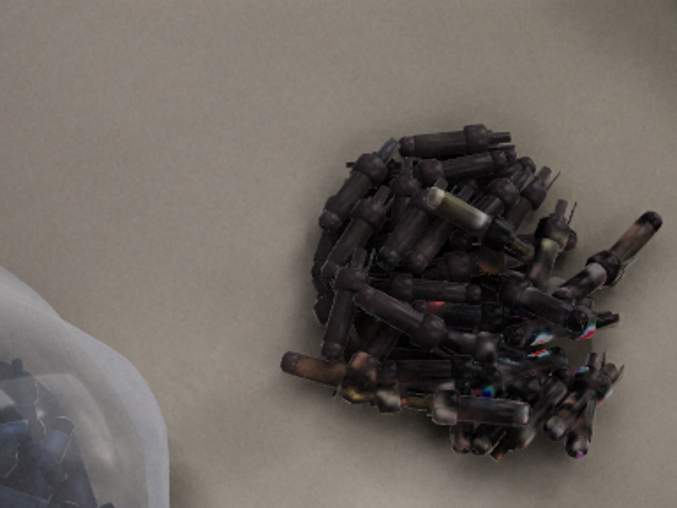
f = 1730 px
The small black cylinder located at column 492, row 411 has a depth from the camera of 10.5 in.
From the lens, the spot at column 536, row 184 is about 11.4 in away.
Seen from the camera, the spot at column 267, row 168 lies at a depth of 11.7 in.
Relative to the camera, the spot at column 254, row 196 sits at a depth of 11.6 in.
